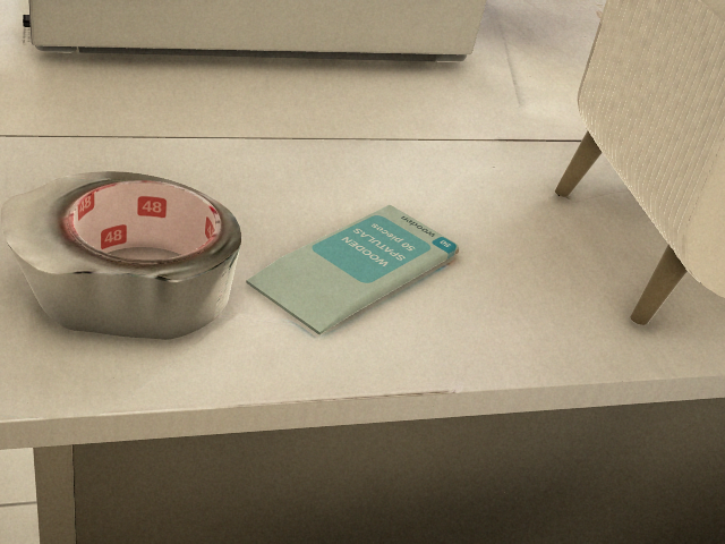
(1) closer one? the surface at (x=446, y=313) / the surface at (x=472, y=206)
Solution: the surface at (x=446, y=313)
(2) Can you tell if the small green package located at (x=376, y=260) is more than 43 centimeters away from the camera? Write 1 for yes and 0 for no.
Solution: 1
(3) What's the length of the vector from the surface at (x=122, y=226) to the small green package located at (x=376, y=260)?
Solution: 14.7 centimeters
